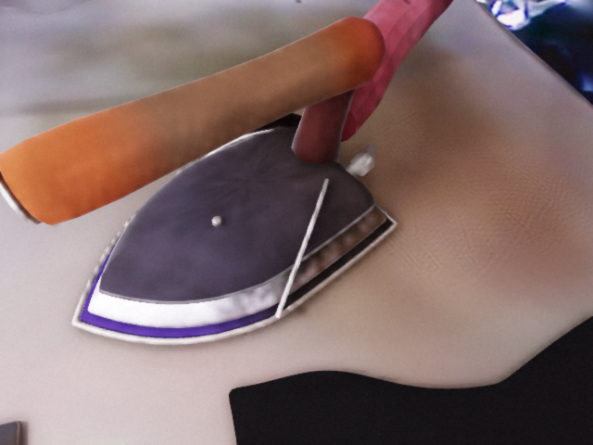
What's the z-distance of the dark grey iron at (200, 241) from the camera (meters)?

0.205 meters

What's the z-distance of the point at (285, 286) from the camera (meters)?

0.229 meters

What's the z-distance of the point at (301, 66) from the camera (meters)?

0.172 meters

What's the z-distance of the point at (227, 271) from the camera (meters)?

0.208 meters

